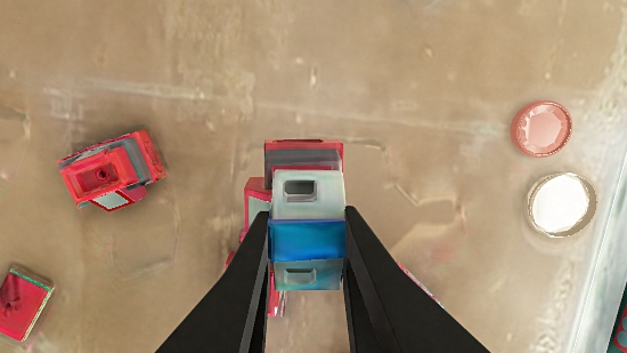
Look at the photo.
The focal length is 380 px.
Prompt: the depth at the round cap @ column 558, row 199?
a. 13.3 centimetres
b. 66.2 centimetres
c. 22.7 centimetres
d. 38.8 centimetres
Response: c

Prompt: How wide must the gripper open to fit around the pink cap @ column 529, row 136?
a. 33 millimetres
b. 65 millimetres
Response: a

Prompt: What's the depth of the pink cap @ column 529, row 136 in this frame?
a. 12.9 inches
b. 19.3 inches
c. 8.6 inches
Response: c

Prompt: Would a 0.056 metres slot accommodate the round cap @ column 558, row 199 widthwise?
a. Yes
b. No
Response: a

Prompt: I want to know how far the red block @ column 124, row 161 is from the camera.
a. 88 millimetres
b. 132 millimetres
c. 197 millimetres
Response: c

